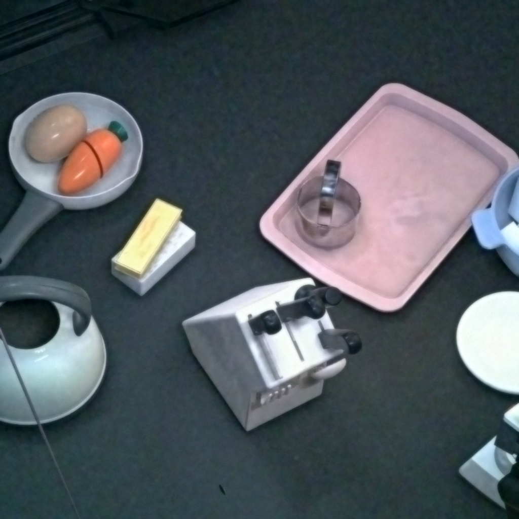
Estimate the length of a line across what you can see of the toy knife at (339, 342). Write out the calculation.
Real size ≈ 1.6 cm
Edge pixels: (339, 350), (340, 329)
Size in pixels = √((340 − 339)² + (350 − 329)²) = 21 px
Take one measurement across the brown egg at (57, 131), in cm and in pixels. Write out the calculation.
Real size ≈ 5.9 cm
Edge pixels: (32, 157), (79, 110)
Size in pixels = √((79 − 32)² + (157 − 110)²) = 66 px
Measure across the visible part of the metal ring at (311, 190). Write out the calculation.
Real size ≈ 5.6 cm
Edge pixels: (297, 198), (359, 211)
Size in pixels = √((359 − 297)² + (211 − 198)²) = 63 px
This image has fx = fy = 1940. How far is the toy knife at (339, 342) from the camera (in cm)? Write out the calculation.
Distance = focal length × real size / size in pixels = 1940 × 1.6 / 21 = 147.8 cm
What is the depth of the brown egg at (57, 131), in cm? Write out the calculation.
Distance = focal length × real size / size in pixels = 1940 × 5.9 / 66 = 173.4 cm
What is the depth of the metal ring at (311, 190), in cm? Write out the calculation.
Distance = focal length × real size / size in pixels = 1940 × 5.6 / 63 = 172.4 cm
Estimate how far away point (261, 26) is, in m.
1.82
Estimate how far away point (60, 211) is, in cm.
167.1
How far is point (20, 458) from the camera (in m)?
1.55
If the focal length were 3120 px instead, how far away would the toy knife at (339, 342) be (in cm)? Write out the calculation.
Distance = focal length × real size / size in pixels = 3120 × 1.6 / 21 = 237.7 cm
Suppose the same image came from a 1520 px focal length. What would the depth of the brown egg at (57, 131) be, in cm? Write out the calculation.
Distance = focal length × real size / size in pixels = 1520 × 5.9 / 66 = 135.9 cm
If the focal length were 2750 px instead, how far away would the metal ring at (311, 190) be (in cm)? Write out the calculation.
Distance = focal length × real size / size in pixels = 2750 × 5.6 / 63 = 244.4 cm
